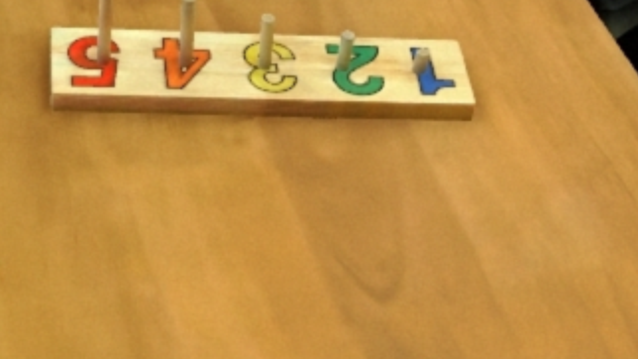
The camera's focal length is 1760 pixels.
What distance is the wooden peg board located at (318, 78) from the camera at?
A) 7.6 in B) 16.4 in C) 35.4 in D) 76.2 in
C) 35.4 in
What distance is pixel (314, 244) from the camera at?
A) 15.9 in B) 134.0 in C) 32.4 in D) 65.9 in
C) 32.4 in
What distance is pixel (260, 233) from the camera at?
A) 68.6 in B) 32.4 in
B) 32.4 in
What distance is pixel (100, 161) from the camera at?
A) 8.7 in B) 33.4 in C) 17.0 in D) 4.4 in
B) 33.4 in
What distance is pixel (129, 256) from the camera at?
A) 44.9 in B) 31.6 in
B) 31.6 in
